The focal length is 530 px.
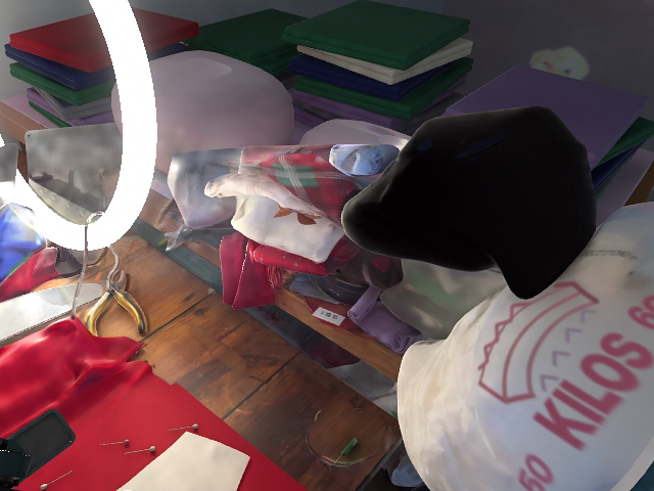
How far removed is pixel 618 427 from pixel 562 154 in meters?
0.279

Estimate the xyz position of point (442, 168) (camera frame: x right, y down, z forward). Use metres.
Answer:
(0.115, -0.077, 0.532)

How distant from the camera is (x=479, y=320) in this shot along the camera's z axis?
0.559m

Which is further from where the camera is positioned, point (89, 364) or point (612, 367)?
point (89, 364)

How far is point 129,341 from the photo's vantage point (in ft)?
2.694

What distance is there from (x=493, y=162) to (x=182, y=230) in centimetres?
51.0

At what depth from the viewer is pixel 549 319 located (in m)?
0.508

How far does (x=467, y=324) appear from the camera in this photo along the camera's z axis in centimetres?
57.8

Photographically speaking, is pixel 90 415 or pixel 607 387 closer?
pixel 607 387

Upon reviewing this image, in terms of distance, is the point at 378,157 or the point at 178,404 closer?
the point at 378,157

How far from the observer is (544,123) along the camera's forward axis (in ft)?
1.968

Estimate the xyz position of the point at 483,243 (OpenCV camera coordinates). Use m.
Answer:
(0.152, -0.002, 0.518)

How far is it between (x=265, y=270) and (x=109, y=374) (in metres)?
0.278

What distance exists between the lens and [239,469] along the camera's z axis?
2.216ft

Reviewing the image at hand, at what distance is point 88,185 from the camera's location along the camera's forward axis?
1017 millimetres

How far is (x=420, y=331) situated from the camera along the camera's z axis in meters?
0.709

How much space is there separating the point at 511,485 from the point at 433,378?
0.121 meters
